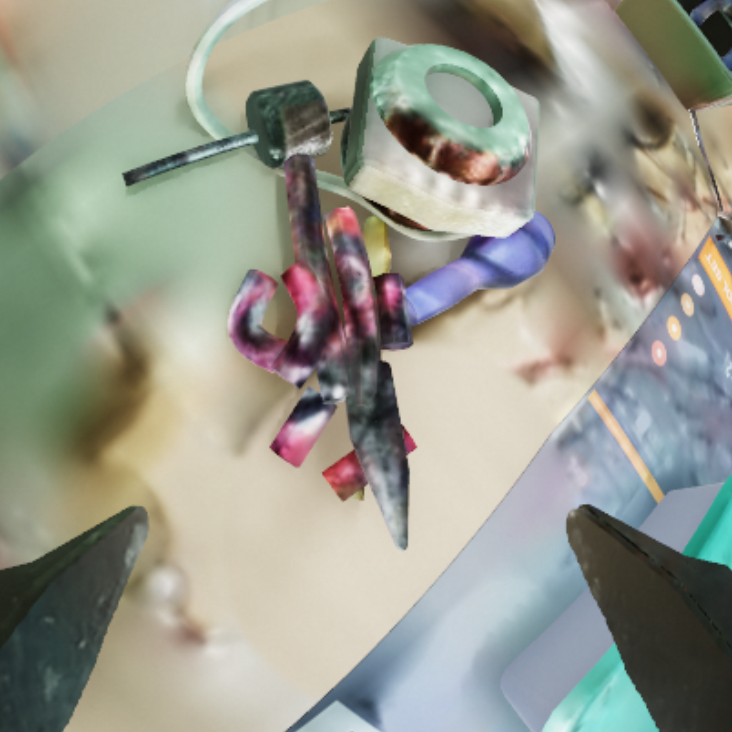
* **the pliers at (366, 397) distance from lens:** 0.16 m
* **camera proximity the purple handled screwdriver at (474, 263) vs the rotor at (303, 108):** the rotor
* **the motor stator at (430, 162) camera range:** 0.15 m
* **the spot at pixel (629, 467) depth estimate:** 0.23 m
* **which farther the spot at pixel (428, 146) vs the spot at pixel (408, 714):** the spot at pixel (408, 714)
